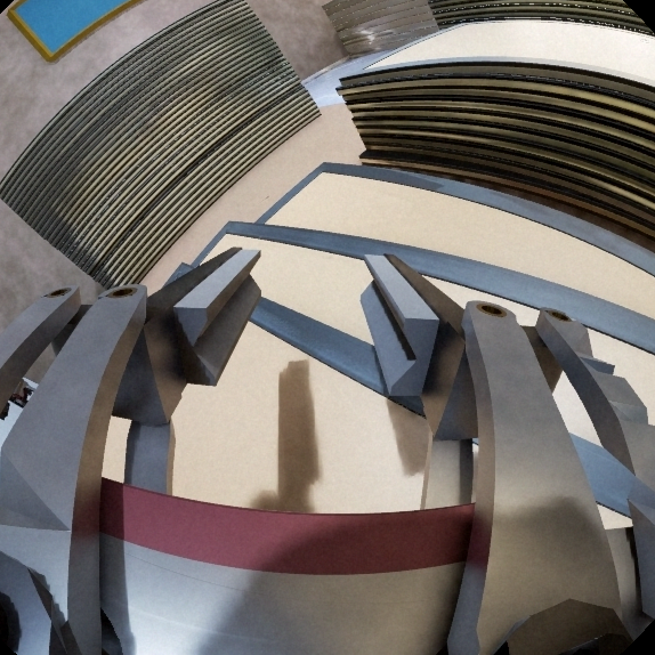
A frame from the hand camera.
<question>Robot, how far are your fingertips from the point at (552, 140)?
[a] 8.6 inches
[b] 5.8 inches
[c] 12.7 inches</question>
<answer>[a] 8.6 inches</answer>
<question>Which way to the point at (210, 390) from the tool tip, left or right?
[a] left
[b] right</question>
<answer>[a] left</answer>
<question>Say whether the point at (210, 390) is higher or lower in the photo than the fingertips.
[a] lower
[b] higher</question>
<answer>[a] lower</answer>
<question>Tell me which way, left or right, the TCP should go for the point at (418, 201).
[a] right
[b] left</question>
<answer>[a] right</answer>
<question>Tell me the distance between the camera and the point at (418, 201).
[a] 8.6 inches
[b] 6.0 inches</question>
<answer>[a] 8.6 inches</answer>
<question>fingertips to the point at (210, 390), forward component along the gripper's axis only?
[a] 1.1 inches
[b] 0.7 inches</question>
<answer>[a] 1.1 inches</answer>
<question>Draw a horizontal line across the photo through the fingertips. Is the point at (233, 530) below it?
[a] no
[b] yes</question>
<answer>[b] yes</answer>
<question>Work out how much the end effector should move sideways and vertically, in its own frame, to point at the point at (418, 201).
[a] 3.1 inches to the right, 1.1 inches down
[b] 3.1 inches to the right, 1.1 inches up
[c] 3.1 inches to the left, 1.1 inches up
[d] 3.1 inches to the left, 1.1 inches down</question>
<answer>[b] 3.1 inches to the right, 1.1 inches up</answer>
